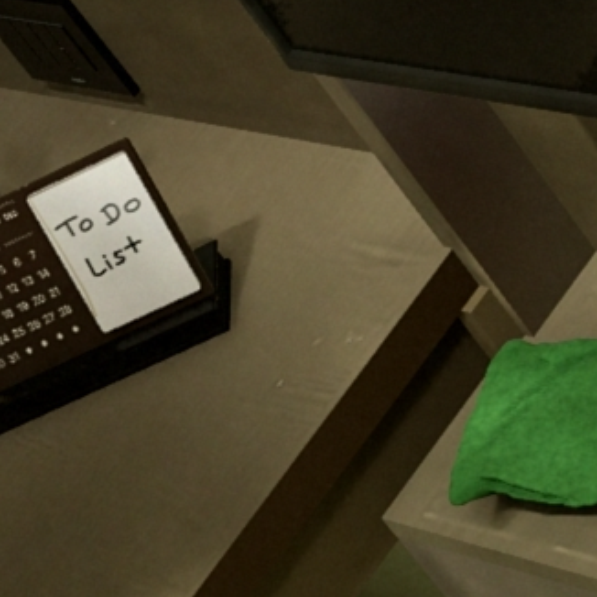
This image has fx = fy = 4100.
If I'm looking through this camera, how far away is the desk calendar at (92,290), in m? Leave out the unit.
2.66
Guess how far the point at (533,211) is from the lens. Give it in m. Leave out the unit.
2.60
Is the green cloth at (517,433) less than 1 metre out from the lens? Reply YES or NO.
NO
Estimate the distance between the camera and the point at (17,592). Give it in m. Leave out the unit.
2.59
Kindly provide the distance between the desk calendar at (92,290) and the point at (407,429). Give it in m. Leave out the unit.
0.22
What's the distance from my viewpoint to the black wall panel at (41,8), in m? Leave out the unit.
2.83
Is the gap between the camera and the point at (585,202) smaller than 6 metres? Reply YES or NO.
YES
